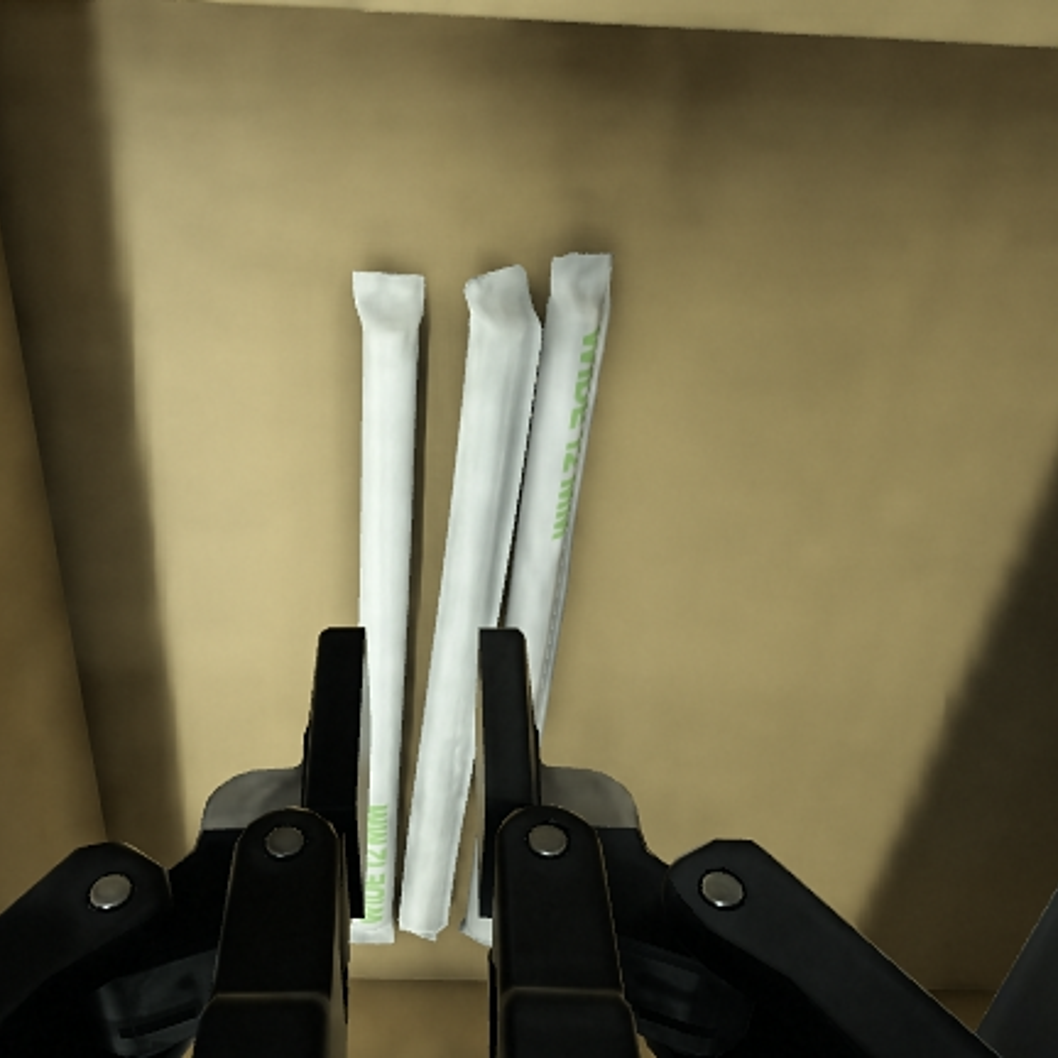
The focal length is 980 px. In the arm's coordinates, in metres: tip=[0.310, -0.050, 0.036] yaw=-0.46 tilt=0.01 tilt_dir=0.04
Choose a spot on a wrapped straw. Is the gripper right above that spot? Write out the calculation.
Wrapped straw: at (500, 366)
Spot straight below the gripper: (418, 403)
Error right in the image ≈ 0.019 m
Error up in the image ≈ 0.015 m
Image right, in the arm's axes = (cos(yaw), sin(yaw)) = (cos(-0.46), sin(-0.46)) = (0.896, -0.444)
Image up, in the arm's axes = (-sin(yaw), cos(yaw)) = (0.444, 0.896)
Move = error right · image right + error up · image up = 0.019 · (0.896, -0.444) + 0.015 · (0.444, 0.896) = (0.024, 0.005) m
New position = tip + move = (0.310, -0.050) + (0.024, 0.005) = (0.334, -0.045) m
Length of the move = √(0.024² + 0.005²) = 0.025 m
Lined up (within 0.02 m)? 0.025 ≥ 0.02, so no
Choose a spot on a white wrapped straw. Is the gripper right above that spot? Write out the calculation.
White wrapped straw: at (537, 589)
Spot straight below the gripper: (418, 403)
Error right in the image ≈ 0.031 m
Error up in the image ≈ -0.047 m
Image right, in the arm's axes = (cos(yaw), sin(yaw)) = (cos(-0.46), sin(-0.46)) = (0.896, -0.444)
Image up, in the arm's axes = (-sin(yaw), cos(yaw)) = (0.444, 0.896)
Move = error right · image right + error up · image up = 0.031 · (0.896, -0.444) + (-0.047) · (0.444, 0.896) = (0.007, -0.056) m
New position = tip + move = (0.310, -0.050) + (0.007, -0.056) = (0.317, -0.106) m
Length of the move = √(0.007² + (-0.056)²) = 0.056 m
Lined up (within 0.02 m)? 0.056 ≥ 0.02, so no
